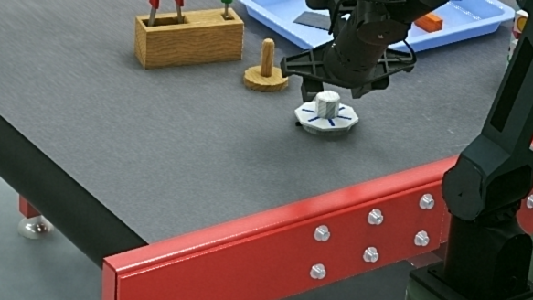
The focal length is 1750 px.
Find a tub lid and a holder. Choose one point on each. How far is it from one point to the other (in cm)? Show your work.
Tub lid: at (322, 116), depth ~ 223.1 cm
Holder: at (157, 45), depth ~ 234.3 cm
Offset across the image ~ 24.0 cm
Depth offset = 234.3 - 223.1 = 11.2 cm
Total distance = sqrt(offset across the image**2 + depth offset**2) = sqrt(24.0**2 + 11.2**2) = 26.5 cm
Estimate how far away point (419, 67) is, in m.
2.42
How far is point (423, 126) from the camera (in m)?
2.27
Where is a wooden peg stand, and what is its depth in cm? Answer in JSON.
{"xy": [261, 79], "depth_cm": 232.7}
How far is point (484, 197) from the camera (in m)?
1.90
